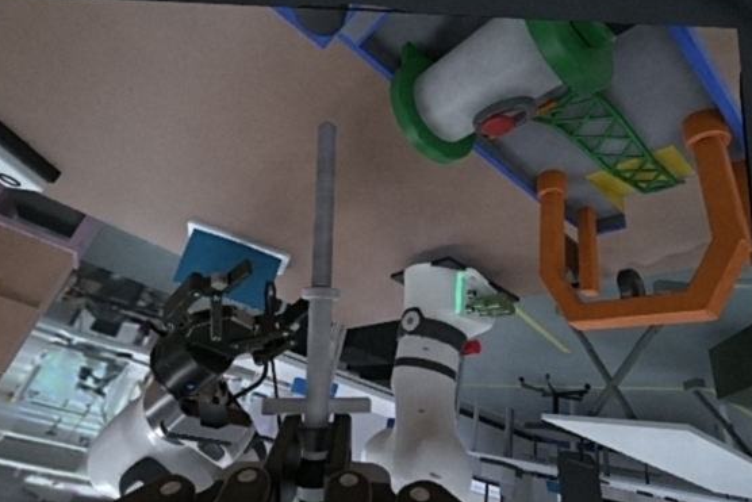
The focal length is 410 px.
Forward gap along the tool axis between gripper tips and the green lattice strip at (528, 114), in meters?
0.026 m forward.
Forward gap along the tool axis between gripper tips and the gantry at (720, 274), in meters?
0.030 m forward.
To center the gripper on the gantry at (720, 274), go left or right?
Right, I think.
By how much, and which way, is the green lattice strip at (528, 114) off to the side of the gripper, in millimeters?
87 mm to the right, roughly.
